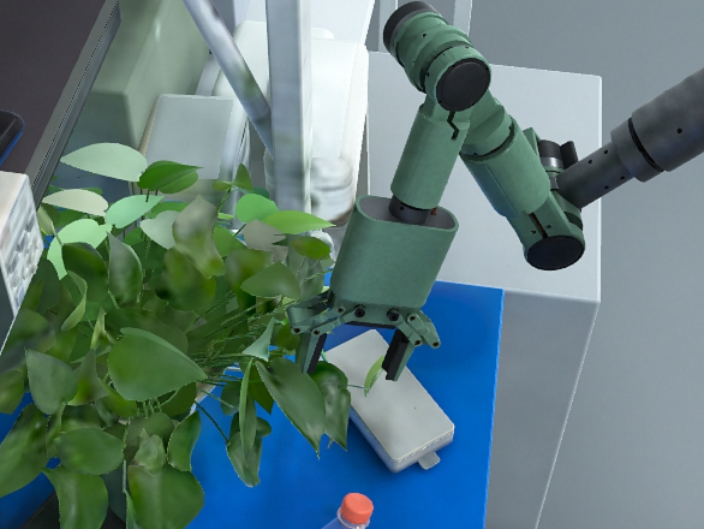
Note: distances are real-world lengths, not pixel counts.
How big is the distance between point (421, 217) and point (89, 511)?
0.465 m

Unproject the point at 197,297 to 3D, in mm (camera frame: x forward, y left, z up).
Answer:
(1173, 162, -35)

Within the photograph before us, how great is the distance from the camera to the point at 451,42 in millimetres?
939

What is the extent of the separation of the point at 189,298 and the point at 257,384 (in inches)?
4.55

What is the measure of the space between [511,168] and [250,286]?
300 millimetres

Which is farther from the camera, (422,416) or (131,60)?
(131,60)

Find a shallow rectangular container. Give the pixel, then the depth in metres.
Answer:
(424, 456), 1.328 metres

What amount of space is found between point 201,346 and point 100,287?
0.138m

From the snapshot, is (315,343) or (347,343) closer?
(315,343)

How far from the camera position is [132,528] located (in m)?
1.144

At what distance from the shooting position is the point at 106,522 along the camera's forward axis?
3.907ft

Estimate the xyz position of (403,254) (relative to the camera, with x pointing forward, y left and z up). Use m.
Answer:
(1.016, -0.047, 0.009)

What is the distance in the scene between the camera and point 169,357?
1104 mm

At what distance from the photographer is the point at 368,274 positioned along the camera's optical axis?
1.023 meters

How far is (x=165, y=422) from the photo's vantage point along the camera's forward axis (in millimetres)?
1145

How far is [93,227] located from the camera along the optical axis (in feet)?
3.983

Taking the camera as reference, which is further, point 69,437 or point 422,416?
point 422,416

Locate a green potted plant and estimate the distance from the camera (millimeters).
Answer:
[145, 316], 1189 millimeters

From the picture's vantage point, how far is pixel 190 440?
44.47 inches
